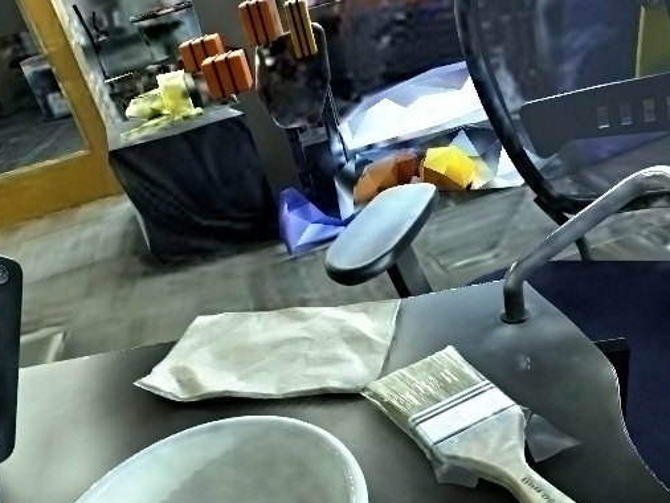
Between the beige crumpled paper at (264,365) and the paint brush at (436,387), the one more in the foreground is the paint brush.
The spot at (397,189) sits 96.4 centimeters from the camera.
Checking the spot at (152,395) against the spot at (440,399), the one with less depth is the spot at (440,399).
